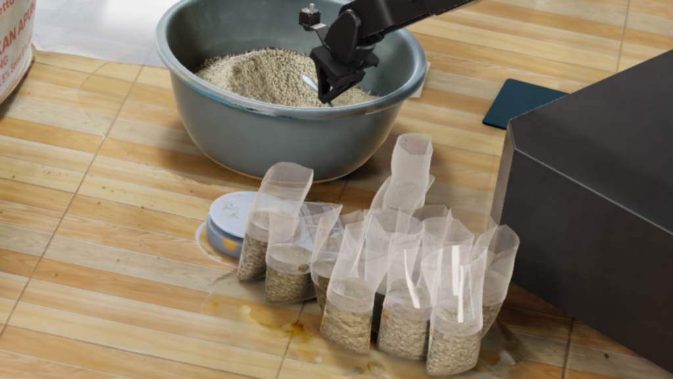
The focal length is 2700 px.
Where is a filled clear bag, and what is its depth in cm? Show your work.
Position in the image: (453, 349)
Edges: (454, 246), (454, 374)
Span in pixels = 374 − 246 = 128 px
Actual span ≈ 18.1 cm
Depth = focal length × actual span / span in pixels = 2700 × 18.1 / 128 = 381.8 cm
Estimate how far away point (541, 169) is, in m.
3.903
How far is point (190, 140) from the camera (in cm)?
433.5
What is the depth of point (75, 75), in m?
4.473
